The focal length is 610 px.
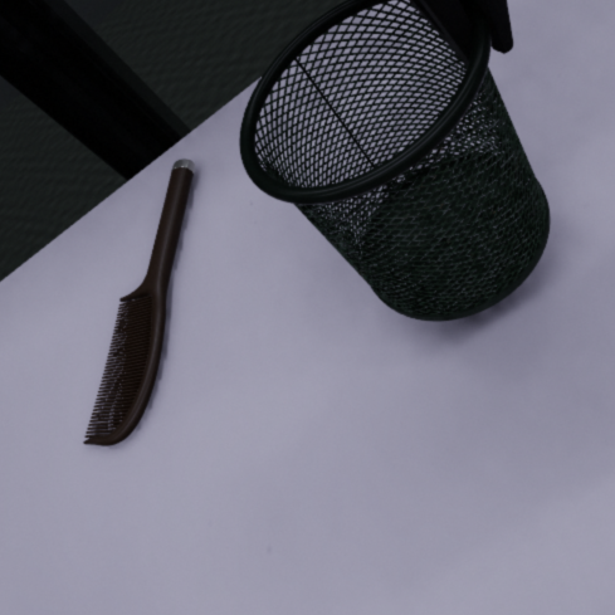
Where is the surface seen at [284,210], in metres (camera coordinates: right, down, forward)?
(-0.015, -0.063, 0.397)

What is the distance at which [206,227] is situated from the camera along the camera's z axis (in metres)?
0.430

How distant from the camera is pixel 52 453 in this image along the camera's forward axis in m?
0.405

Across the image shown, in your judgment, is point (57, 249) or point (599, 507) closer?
point (599, 507)

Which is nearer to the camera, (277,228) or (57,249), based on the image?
(277,228)

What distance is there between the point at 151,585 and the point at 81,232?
0.995ft

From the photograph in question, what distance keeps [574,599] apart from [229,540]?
160 millimetres

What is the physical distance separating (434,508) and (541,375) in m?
0.073

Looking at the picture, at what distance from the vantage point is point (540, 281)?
285 millimetres

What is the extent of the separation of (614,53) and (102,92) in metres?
0.640

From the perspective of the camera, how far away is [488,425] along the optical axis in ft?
0.874

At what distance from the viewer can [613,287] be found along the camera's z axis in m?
0.266

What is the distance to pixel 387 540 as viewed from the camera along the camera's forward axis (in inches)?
10.45

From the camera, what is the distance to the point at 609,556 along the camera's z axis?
22.2cm

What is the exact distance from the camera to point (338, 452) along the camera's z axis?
0.976 feet

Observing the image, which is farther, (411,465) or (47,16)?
(47,16)

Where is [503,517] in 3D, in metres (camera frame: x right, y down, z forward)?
(0.079, 0.084, 0.246)
